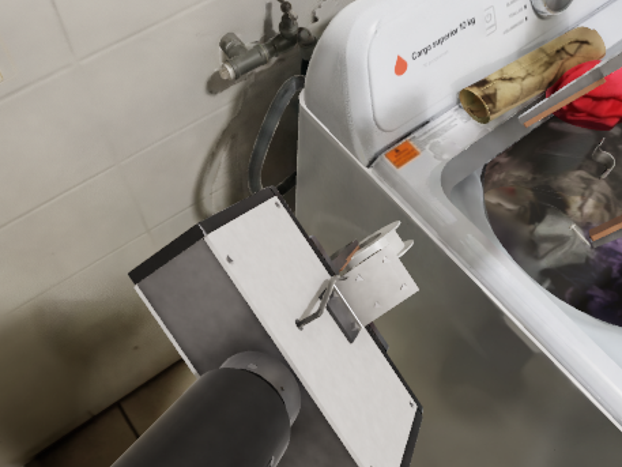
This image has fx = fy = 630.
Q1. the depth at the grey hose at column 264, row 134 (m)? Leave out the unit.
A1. 0.792

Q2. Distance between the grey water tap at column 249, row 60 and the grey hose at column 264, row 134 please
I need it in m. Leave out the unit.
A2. 0.114

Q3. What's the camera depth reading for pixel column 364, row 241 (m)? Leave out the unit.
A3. 0.427

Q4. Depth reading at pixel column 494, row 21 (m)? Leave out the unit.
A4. 0.729

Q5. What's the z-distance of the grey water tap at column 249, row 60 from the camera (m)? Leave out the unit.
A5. 0.834

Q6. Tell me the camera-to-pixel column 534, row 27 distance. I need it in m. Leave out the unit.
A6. 0.772

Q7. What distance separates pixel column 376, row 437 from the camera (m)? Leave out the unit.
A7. 0.270

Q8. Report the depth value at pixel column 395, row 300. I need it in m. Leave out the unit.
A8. 0.310

